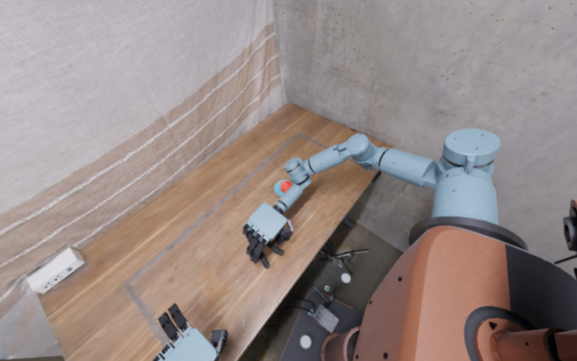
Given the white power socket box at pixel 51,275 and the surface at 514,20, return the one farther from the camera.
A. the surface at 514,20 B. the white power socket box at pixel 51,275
B.
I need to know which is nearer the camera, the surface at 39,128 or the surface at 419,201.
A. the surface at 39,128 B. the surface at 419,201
A.
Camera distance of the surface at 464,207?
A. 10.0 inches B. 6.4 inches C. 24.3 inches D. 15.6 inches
D.
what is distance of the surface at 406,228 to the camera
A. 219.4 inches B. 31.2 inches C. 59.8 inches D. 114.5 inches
C.
